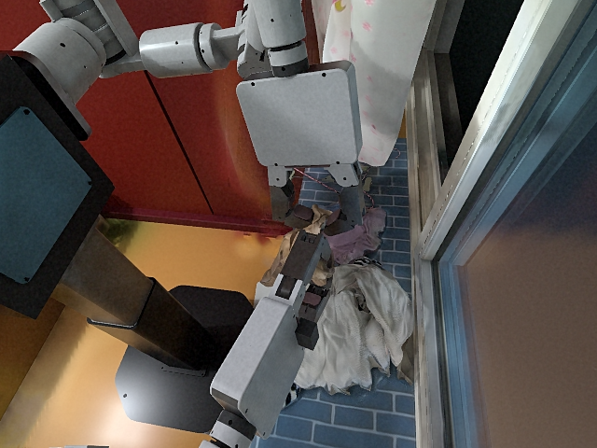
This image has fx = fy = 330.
Input: Please verify whether the lens is less than 3.5 m from the spot at pixel (96,418).
Output: yes
Input: What's the spatial distance between the spot at pixel (192,39) and the spot at pixel (120,347) (m)? Reply in plain English.
Output: The vector from the spot at pixel (192,39) to the spot at pixel (120,347) has a length of 1.47 m.
Input: What is the Euclidean distance between the spot at pixel (243,251) and the spot at pixel (96,418) (m)? Reply in plain English.
Output: The actual distance between the spot at pixel (243,251) and the spot at pixel (96,418) is close to 0.97 m.
Input: Which one is less deep in the scene, the spot at pixel (192,39) or the spot at pixel (243,251)? Reply in plain English.
Output: The nearer to the camera, of the spot at pixel (192,39) and the spot at pixel (243,251), is the spot at pixel (192,39).
Input: Give me the depth of the spot at pixel (522,51). Answer in m. Reply in plain English.
Output: The camera is separated from the spot at pixel (522,51) by 0.36 m.
Input: How far from the camera would you say the spot at pixel (399,391) is (m)? Reply in plain English.
Output: From the lens, the spot at pixel (399,391) is about 0.68 m away.
